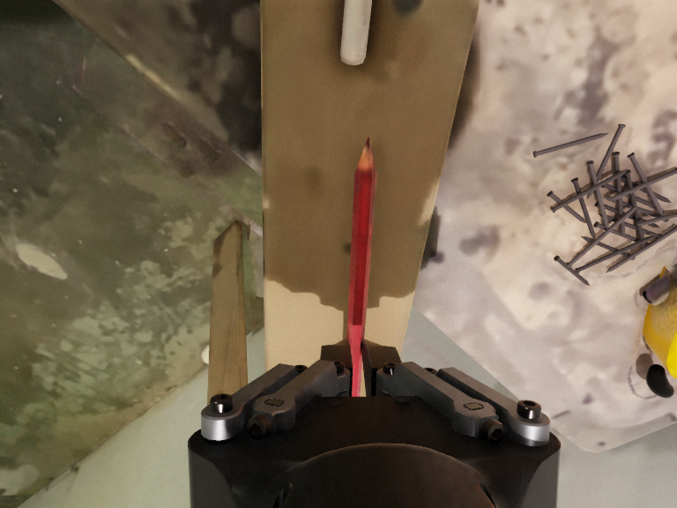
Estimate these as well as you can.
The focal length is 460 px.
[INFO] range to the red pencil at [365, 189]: 0.174 m.
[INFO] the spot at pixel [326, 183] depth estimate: 0.217 m.
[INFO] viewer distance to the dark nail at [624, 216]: 0.236 m.
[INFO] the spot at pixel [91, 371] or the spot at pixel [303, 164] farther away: The spot at pixel [91, 371].
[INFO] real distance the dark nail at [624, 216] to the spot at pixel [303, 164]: 0.166 m.
